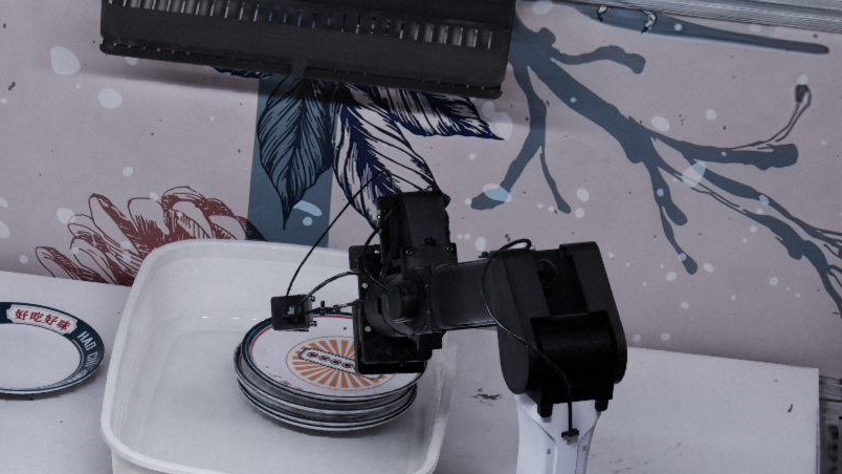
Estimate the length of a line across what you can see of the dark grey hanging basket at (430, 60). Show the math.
Actual span ~ 39.7 cm
Opposite edges: (100, 49), (508, 49)
Apparent span = 508 - 100 = 408 px
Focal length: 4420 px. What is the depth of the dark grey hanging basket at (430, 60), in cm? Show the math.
Depth = focal length * actual span / apparent span = 4420 * 39.7 / 408 = 430.1 cm
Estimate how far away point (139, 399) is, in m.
4.35
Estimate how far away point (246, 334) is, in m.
4.38
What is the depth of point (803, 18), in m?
4.29
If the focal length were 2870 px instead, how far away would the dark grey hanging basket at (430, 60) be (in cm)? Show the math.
Depth = focal length * actual span / apparent span = 2870 * 39.7 / 408 = 279.3 cm
